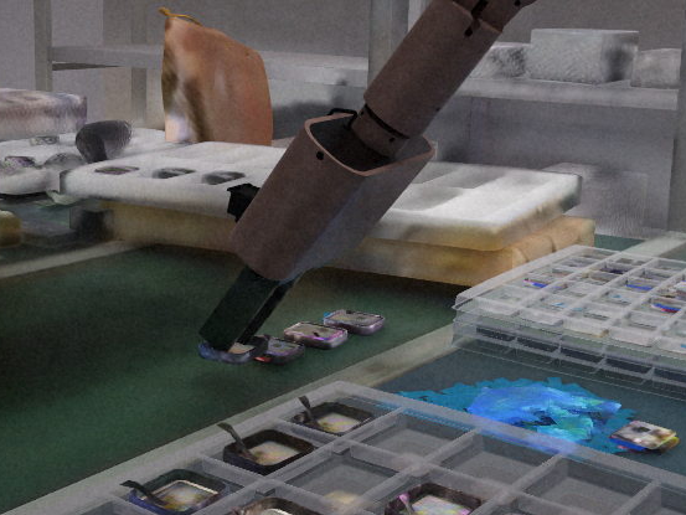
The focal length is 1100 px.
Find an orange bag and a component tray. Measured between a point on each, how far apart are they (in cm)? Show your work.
Orange bag: at (207, 108), depth ≈ 159.3 cm
Component tray: at (504, 297), depth ≈ 93.0 cm
Offset across the image ≈ 38.4 cm
Depth offset = 159.3 - 93.0 = 66.3 cm
Distance = sqrt(offset across the image^2 + depth offset^2) = sqrt(38.4^2 + 66.3^2) = 76.6 cm
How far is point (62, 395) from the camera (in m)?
0.784
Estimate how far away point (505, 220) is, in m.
1.038
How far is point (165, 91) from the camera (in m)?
1.636
